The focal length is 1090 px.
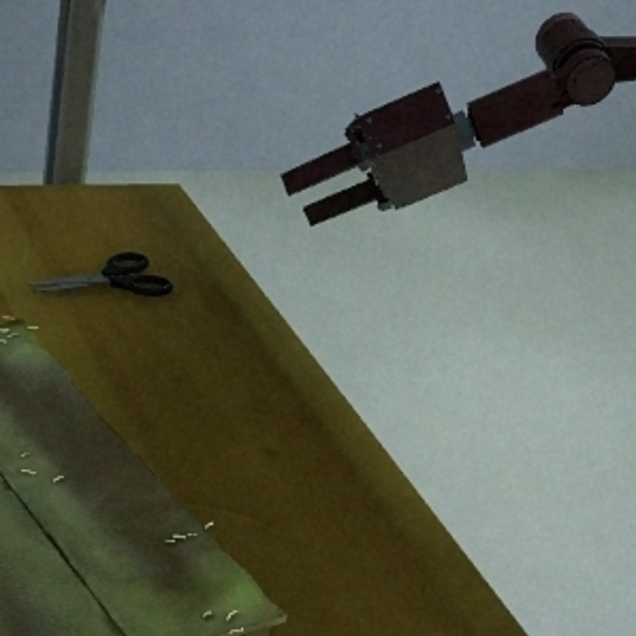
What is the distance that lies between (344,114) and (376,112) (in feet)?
6.640

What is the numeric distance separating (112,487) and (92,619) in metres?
0.084

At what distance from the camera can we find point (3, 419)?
538mm

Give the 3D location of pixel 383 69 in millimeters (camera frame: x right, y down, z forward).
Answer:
(175, -655, 3012)

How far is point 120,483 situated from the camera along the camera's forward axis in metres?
0.519

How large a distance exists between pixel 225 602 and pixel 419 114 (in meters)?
0.658

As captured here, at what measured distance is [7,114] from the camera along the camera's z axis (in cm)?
257.8

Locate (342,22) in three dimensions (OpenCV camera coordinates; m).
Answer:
(0.063, -0.738, 2.870)

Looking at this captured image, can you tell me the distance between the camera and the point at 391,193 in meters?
1.134

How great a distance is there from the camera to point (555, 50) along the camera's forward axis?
3.622 ft

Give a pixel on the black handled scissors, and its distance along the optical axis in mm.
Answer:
(118, 274), 967 mm

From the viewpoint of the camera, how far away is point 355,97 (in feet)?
9.907

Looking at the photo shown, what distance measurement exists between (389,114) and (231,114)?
1.875m

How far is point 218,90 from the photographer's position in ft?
9.213

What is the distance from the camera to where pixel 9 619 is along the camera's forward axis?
0.435m
